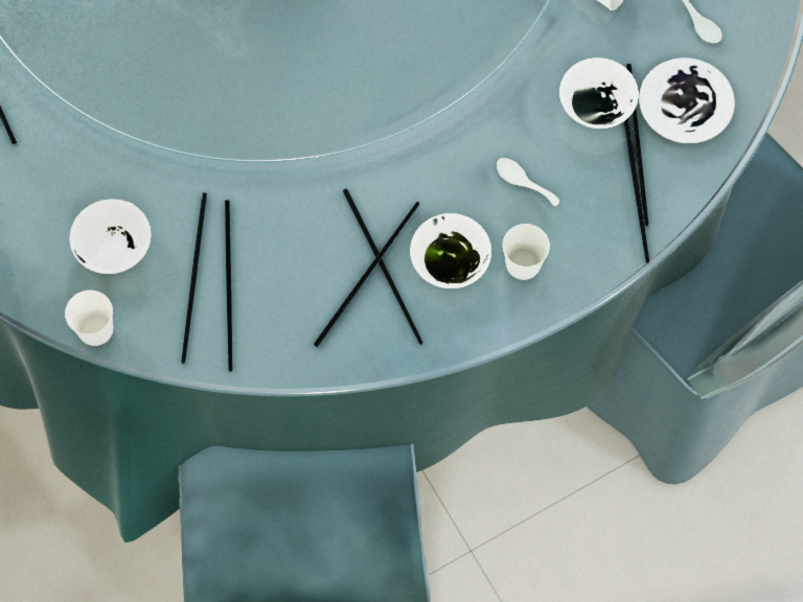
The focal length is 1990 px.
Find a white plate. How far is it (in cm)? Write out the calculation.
Position in the image: (705, 111)
Opposite edges: (639, 100), (733, 100)
Span in the image = 733 − 639 = 94 px
True span ≈ 14.2 cm
Distance from the camera = focal length × true span ÷ span in the image = 1990 × 14.2 ÷ 94 = 300.6 cm
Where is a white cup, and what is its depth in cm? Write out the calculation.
Position in the image: (524, 260)
Opposite edges: (510, 273), (536, 226)
Span in the image = √((536 − 510)² + (273 − 226)²) = 54 px
True span ≈ 8.1 cm
Distance from the camera = focal length × true span ÷ span in the image = 1990 × 8.1 ÷ 54 = 298.5 cm
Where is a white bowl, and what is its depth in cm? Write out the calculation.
Position in the image: (125, 238)
Opposite edges: (70, 236), (150, 236)
Span in the image = 150 − 70 = 80 px
True span ≈ 11.6 cm
Distance from the camera = focal length × true span ÷ span in the image = 1990 × 11.6 ÷ 80 = 288.6 cm
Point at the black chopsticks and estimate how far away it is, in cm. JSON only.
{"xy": [627, 135], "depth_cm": 298.1}
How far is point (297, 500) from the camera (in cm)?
310.4
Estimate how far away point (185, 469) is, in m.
3.133
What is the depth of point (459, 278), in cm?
289.5
